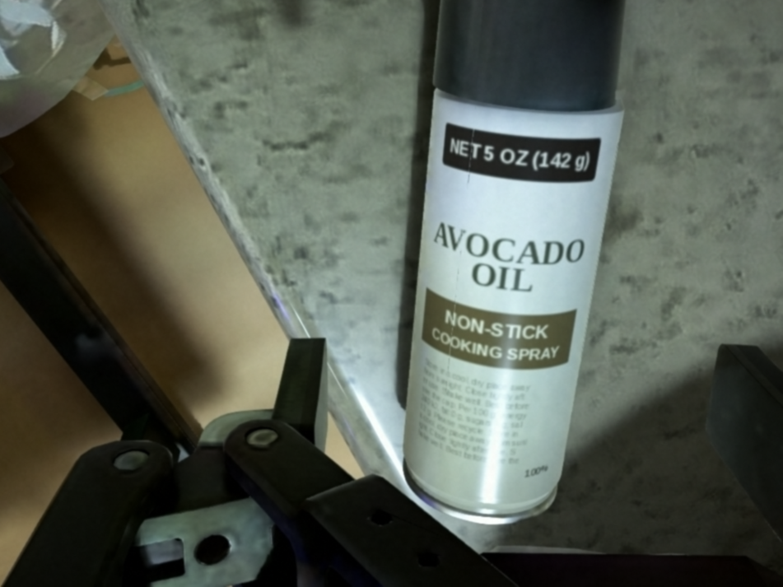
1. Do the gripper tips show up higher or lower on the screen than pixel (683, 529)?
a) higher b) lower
a) higher
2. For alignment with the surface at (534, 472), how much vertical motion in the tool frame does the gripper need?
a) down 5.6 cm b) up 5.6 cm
a) down 5.6 cm
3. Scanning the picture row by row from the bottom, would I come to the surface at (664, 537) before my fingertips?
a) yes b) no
a) yes
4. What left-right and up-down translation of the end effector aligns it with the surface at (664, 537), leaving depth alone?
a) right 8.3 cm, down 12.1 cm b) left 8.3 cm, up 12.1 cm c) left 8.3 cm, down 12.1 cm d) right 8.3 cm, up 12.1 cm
a) right 8.3 cm, down 12.1 cm
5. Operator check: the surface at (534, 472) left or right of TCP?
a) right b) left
a) right
